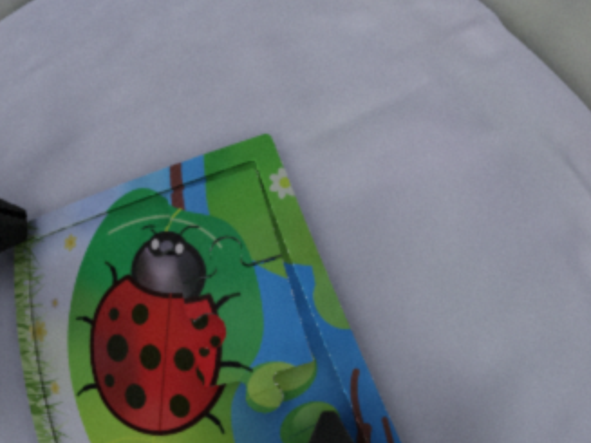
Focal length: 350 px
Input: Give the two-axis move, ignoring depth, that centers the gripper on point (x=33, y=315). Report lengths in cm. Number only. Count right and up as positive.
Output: (-13.5, 1.6)
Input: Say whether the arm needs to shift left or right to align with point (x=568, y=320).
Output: right
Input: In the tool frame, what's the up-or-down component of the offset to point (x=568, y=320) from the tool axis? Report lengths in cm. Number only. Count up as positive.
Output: 1.7
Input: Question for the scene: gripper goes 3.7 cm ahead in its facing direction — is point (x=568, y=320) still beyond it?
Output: No.
